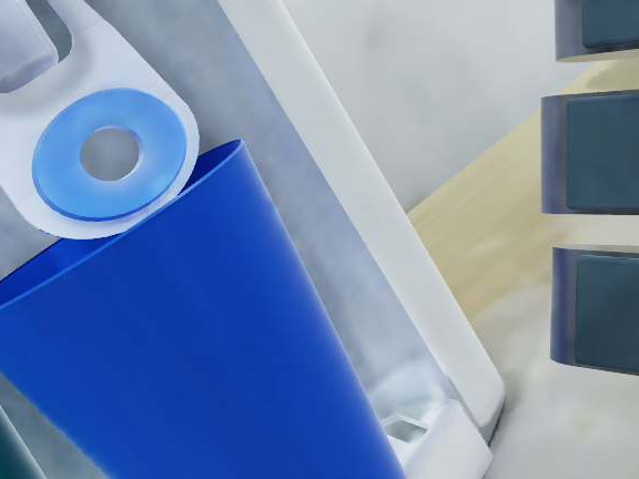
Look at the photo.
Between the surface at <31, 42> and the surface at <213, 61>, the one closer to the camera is the surface at <31, 42>.
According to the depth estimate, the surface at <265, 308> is 16.7cm from the camera.
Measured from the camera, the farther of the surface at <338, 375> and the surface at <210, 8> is the surface at <210, 8>.
